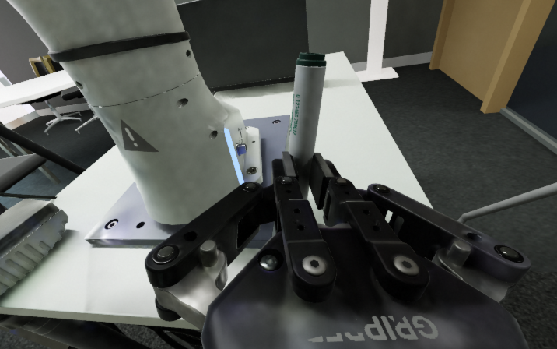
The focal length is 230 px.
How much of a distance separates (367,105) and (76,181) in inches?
23.77

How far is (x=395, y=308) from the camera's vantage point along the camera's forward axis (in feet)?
0.203

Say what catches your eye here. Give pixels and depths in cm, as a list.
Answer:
- grey whiteboard eraser [31, 232]: 27.3 cm
- white marker [308, 120]: 13.2 cm

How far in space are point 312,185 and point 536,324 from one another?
1.056 meters

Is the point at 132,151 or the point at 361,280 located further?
the point at 132,151

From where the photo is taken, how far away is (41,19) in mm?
149

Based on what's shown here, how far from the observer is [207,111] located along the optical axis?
0.238 metres

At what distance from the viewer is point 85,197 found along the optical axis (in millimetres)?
382

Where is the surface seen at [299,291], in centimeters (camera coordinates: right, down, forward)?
(0.6, 3.0, 5.9)

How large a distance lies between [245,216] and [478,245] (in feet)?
0.302

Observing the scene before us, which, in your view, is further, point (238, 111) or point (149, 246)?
point (238, 111)

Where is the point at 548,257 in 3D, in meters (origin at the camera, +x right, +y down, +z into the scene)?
(0.983, 0.300, 0.858)

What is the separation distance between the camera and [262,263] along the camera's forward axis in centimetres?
7.1

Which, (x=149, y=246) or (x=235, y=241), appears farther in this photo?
(x=149, y=246)

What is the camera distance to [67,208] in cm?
36.6

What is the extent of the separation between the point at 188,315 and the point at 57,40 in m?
0.213

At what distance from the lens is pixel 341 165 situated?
34.2 centimetres

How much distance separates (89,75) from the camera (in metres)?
0.172
